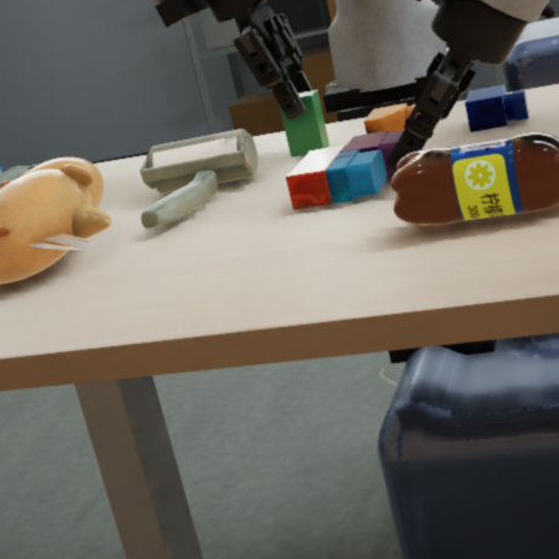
1. In terms of distance to the camera, which is greater: point (531, 517) or the red toy block @ (305, 186)?
point (531, 517)
2. How far from the camera would you say the brown drink bottle @ (539, 167) is in m?
Looks like 0.87 metres.
3. Has point (10, 316) got more than 0.71 metres of space between it and the camera? Reply YES or NO.
YES
